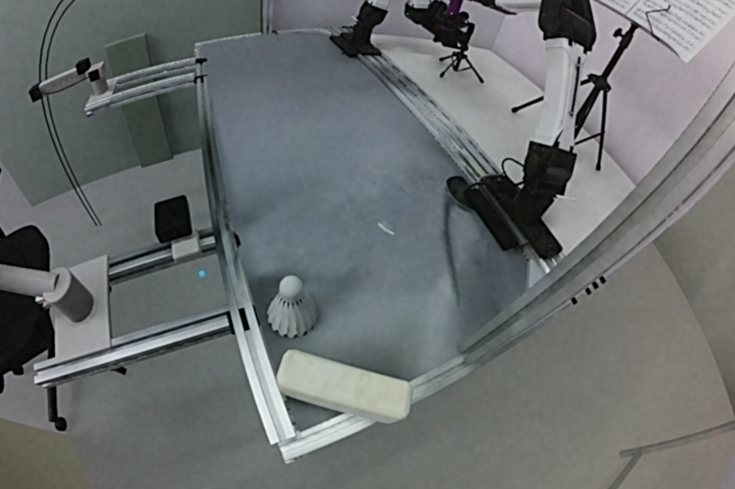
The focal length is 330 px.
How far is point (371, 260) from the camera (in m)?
0.478
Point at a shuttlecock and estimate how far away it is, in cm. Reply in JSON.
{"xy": [284, 325], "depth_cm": 38.1}
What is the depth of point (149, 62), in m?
1.010
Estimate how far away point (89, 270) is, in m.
0.364
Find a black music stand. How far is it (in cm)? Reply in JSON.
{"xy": [624, 41], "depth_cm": 44.1}
